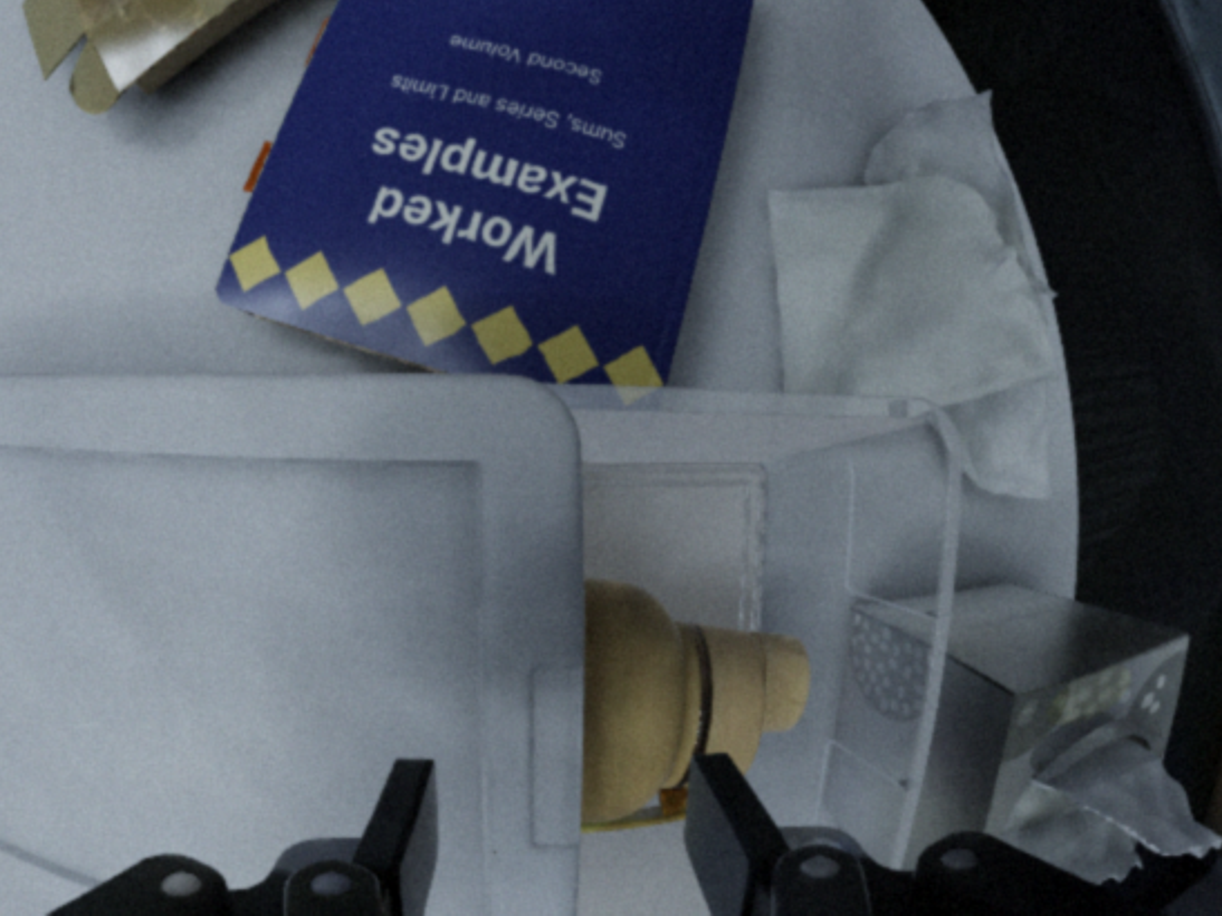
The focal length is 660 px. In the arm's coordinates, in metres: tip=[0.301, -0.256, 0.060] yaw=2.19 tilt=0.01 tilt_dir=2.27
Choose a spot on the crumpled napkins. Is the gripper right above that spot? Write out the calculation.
Crumpled napkins: at (905, 329)
Spot straight below the gripper: (550, 705)
Offset right in the picture ≈ 0.163 m
Offset up in the picture ≈ 0.113 m
Picture right, in the arm's axes = (cos(yaw), sin(yaw)) = (cos(2.19), sin(2.19)) = (-0.580, 0.814)
Picture up, in the arm's axes = (-sin(yaw), cos(yaw)) = (-0.814, -0.580)
Move = offset right × picture right + offset up × picture up = 0.163 × (-0.580, 0.814) + 0.113 × (-0.814, -0.580) = (-0.187, 0.067) m
Target = tip + move = (0.301, -0.256) + (-0.187, 0.067) = (0.114, -0.189) m
Distance to move = √((-0.187)² + 0.067²) = 0.199 m
Lined up (within 0.02 m)? 0.199 ≥ 0.02, so no
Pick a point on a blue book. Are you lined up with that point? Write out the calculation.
Blue book: at (550, 74)
Spot straight below the gripper: (550, 705)
Offset right in the picture ≈ 0.005 m
Offset up in the picture ≈ 0.216 m
Picture right, in the arm's axes = (cos(yaw), sin(yaw)) = (cos(2.19), sin(2.19)) = (-0.580, 0.814)
Picture up, in the arm's axes = (-sin(yaw), cos(yaw)) = (-0.814, -0.580)
Move = offset right × picture right + offset up × picture up = 0.005 × (-0.580, 0.814) + 0.216 × (-0.814, -0.580) = (-0.179, -0.121) m
Target = tip + move = (0.301, -0.256) + (-0.179, -0.121) = (0.122, -0.377) m
Distance to move = √((-0.179)² + (-0.121)²) = 0.216 m
Lined up (within 0.02 m)? 0.216 ≥ 0.02, so no
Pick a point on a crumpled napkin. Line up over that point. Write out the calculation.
Crumpled napkin: at (919, 137)
Spot straight below the gripper: (550, 705)
Offset right in the picture ≈ 0.189 m
Offset up in the picture ≈ 0.210 m
Picture right, in the arm's axes = (cos(yaw), sin(yaw)) = (cos(2.19), sin(2.19)) = (-0.580, 0.814)
Picture up, in the arm's axes = (-sin(yaw), cos(yaw)) = (-0.814, -0.580)
Move = offset right × picture right + offset up × picture up = 0.189 × (-0.580, 0.814) + 0.210 × (-0.814, -0.580) = (-0.281, 0.032) m
Target = tip + move = (0.301, -0.256) + (-0.281, 0.032) = (0.020, -0.224) m
Distance to move = √((-0.281)² + 0.032²) = 0.283 m
Already lined up (within 0.02 m)? 0.283 ≥ 0.02, so no
